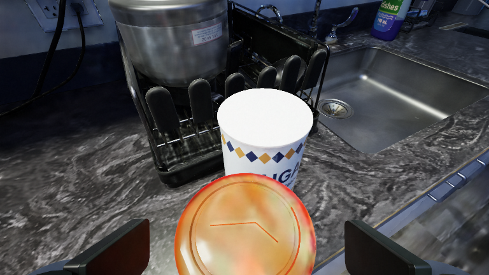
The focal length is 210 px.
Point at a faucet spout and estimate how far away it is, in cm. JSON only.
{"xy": [318, 4], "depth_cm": 64.0}
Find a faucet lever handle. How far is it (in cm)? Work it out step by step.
Location: (352, 14)
Endpoints: (332, 30), (358, 10)
Apparent size = sqrt((358 - 332)**2 + (30 - 10)**2) = 33 px
Real size ~ 12.2 cm
Depth = focal length * real size / apparent size = 210 * 12.2 / 33 = 77.6 cm
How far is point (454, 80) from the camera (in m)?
0.618
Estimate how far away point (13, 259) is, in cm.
25.0
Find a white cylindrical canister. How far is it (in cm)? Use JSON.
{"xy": [280, 135], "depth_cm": 14.4}
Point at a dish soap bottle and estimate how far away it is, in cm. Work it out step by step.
Location: (390, 28)
Endpoints: (377, 12), (402, 22)
Apparent size = sqrt((402 - 377)**2 + (22 - 12)**2) = 27 px
Real size ~ 10.0 cm
Depth = focal length * real size / apparent size = 210 * 10.0 / 27 = 77.8 cm
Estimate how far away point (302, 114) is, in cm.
16.1
